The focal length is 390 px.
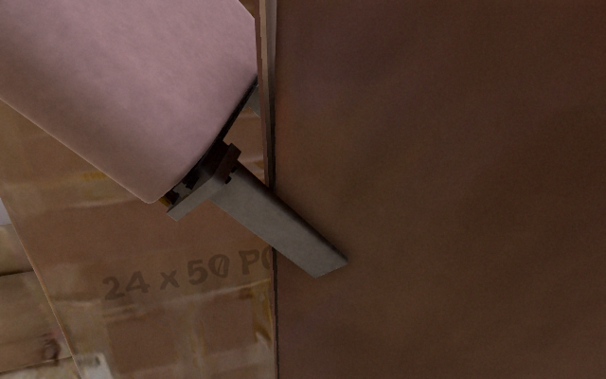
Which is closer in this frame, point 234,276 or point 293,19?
point 293,19

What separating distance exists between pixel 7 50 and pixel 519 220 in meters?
0.21

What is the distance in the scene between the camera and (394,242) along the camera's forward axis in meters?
0.20

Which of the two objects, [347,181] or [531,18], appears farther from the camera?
[347,181]

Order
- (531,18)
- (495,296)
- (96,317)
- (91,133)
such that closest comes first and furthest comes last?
1. (531,18)
2. (91,133)
3. (495,296)
4. (96,317)

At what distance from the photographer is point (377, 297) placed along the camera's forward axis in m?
0.24

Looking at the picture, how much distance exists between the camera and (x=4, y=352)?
708 millimetres

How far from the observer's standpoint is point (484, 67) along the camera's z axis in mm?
140

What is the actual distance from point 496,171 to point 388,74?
0.06 meters

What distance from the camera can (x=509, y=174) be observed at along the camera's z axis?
16.5 centimetres

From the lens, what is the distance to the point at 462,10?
0.13 m

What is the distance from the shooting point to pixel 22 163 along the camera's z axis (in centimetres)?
43.3

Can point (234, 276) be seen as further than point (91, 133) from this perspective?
Yes

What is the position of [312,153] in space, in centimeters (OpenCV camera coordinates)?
(0.5, -1.6, 17.9)

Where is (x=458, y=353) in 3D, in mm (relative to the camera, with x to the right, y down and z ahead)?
(103, 108, 259)

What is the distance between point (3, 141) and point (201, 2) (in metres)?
0.35

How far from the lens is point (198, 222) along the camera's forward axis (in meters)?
0.51

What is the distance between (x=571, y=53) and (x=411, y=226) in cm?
9.7

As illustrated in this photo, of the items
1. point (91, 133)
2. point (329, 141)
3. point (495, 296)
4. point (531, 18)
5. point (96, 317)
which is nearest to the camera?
point (531, 18)

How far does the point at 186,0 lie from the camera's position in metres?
0.20

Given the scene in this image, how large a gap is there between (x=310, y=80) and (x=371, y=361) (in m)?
0.22

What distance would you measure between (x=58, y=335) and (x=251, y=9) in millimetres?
691

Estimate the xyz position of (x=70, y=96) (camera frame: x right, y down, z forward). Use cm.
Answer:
(-8.3, -3.3, 14.0)
